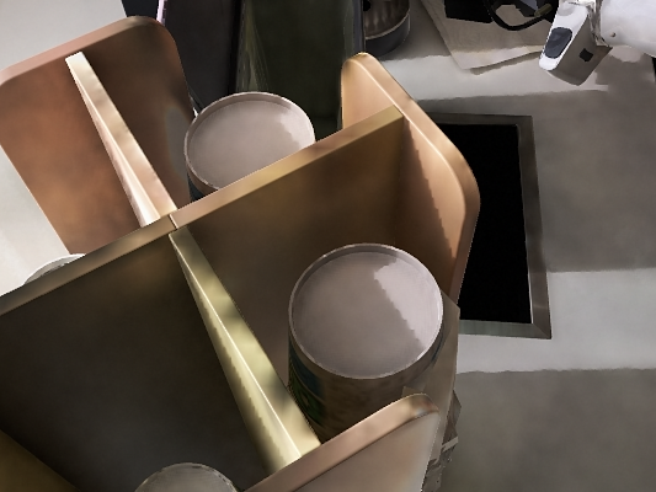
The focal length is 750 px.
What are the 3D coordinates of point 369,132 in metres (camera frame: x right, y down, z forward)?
(0.016, -0.045, 0.296)

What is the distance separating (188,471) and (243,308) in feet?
0.330

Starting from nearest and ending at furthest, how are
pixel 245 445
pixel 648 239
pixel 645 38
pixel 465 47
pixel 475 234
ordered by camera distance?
pixel 245 445
pixel 645 38
pixel 648 239
pixel 465 47
pixel 475 234

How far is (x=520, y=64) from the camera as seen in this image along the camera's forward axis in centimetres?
93.9

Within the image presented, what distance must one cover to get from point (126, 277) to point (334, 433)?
0.115 meters

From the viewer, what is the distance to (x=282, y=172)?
0.287m

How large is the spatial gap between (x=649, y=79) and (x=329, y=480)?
83.2cm

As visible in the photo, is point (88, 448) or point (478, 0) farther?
point (478, 0)

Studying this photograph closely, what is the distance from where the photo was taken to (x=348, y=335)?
0.297 metres

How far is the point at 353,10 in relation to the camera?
70.2 cm

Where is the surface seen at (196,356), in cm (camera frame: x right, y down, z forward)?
(-6.3, 5.3, 36.0)

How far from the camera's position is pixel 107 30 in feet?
1.086

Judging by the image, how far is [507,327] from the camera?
0.753 meters

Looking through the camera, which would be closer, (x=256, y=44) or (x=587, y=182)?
(x=256, y=44)

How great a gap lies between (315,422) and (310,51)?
56.3 cm

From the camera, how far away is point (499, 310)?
109.6cm

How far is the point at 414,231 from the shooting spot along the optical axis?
1.151 ft

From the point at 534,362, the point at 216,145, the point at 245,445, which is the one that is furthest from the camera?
the point at 534,362

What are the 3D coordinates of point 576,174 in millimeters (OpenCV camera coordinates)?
(279, -81, 850)

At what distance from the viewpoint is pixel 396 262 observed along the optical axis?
1.028 feet

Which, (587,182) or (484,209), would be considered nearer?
(587,182)

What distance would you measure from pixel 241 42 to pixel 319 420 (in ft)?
1.460

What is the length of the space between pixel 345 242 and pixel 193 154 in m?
0.083
